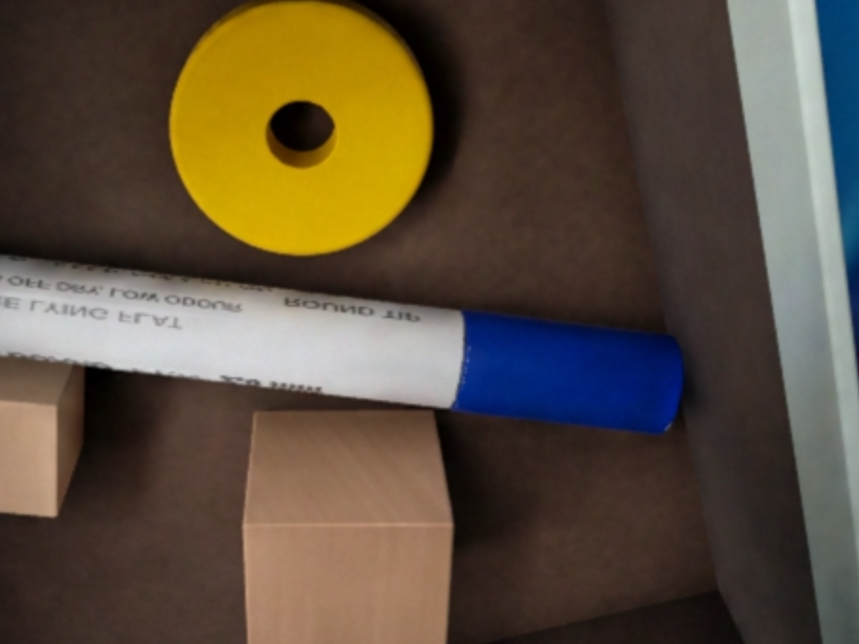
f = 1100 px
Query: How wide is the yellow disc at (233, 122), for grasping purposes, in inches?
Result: roughly 1.4 inches
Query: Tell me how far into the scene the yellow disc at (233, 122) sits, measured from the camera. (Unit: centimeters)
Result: roughly 15.0 centimeters
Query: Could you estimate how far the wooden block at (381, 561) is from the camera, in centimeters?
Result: roughly 15.5 centimeters
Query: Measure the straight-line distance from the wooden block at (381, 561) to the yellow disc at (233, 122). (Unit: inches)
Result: roughly 2.5 inches
